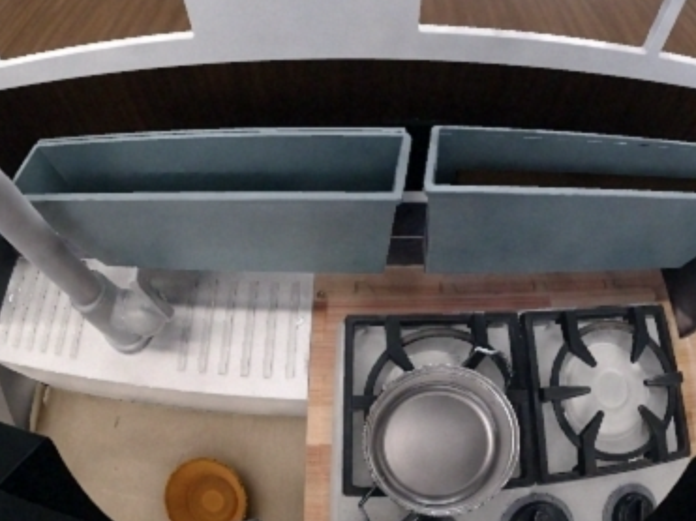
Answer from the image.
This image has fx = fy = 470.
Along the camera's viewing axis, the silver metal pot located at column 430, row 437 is 30 cm out.
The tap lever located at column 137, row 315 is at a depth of 32 cm.
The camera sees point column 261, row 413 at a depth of 43 cm.
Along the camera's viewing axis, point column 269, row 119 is 44 cm out.
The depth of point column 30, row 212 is 23 cm.
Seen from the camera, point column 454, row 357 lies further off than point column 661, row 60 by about 16 cm.
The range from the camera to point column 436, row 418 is 30 cm.
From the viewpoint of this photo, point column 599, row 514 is 28 cm away.
